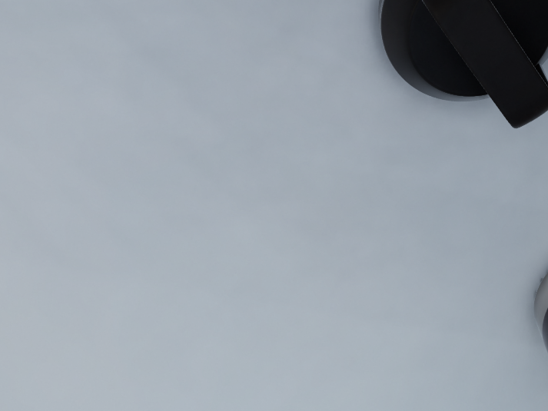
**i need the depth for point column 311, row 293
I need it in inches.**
17.8

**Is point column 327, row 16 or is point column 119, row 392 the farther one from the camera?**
point column 119, row 392

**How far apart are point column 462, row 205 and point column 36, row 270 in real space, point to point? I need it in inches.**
8.6

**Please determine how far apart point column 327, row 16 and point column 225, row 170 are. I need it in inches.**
3.5

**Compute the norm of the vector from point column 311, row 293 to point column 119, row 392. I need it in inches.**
5.2

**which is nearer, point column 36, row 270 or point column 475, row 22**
point column 475, row 22

